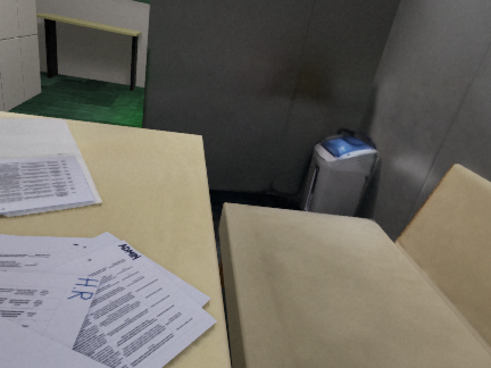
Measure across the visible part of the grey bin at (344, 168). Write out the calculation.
Real size ≈ 37.9 cm
Edge pixels: (309, 169), (366, 182)
Size in the image = √((366 − 309)² + (182 − 169)²) = 58 px
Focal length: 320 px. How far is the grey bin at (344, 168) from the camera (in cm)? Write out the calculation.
Depth = focal length × real size ÷ size in the image = 320 × 37.9 ÷ 58 = 209.1 cm
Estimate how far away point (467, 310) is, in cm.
114.2
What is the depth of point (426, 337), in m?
0.907
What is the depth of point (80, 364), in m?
0.324
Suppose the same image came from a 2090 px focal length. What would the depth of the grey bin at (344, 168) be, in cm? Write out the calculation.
Depth = focal length × real size ÷ size in the image = 2090 × 37.9 ÷ 58 = 1365.7 cm
